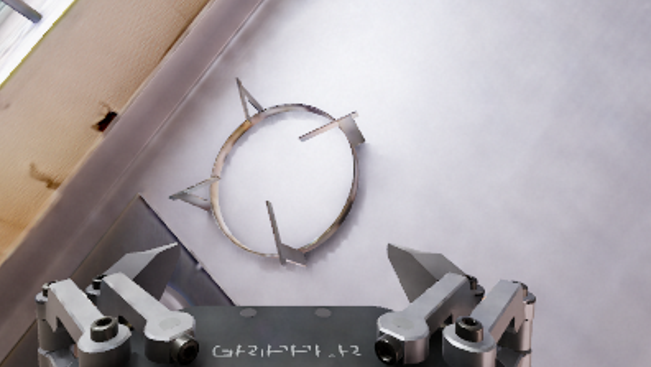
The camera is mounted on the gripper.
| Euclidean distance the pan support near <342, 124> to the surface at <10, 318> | 555 mm |
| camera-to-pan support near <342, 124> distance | 371 mm |
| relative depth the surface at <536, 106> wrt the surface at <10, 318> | -126 mm |
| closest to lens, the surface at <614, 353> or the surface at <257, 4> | the surface at <614, 353> |
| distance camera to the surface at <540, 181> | 360 mm |
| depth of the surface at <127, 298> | 92 mm |
